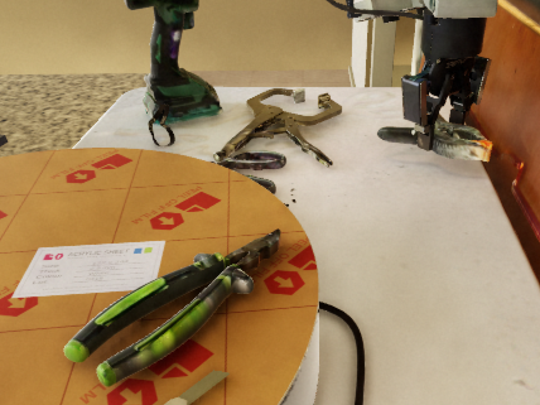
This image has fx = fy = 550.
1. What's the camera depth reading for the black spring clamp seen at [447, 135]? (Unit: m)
roughly 0.696 metres
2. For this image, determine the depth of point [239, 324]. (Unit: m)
roughly 0.375 metres
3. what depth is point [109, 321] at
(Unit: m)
roughly 0.357 metres
